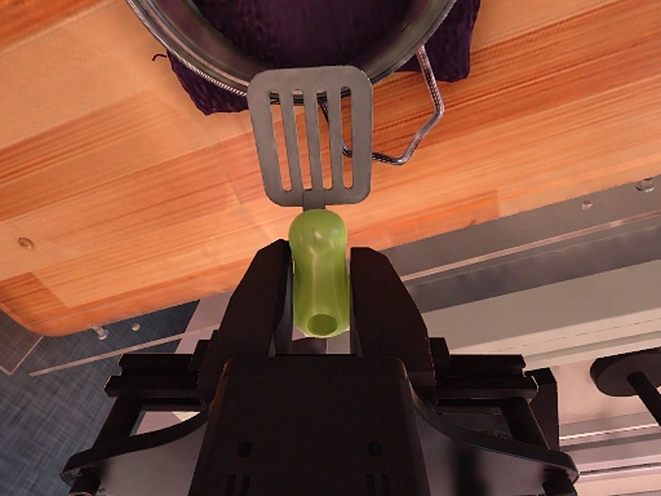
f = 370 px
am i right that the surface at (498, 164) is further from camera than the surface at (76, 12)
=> yes
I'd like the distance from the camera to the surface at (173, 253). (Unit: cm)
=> 19.7 cm
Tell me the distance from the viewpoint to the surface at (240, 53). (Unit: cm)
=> 12.8 cm
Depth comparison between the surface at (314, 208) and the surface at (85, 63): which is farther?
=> the surface at (85, 63)
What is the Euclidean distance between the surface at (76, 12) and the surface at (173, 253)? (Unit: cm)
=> 10.9 cm
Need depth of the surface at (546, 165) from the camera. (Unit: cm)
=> 16.4 cm
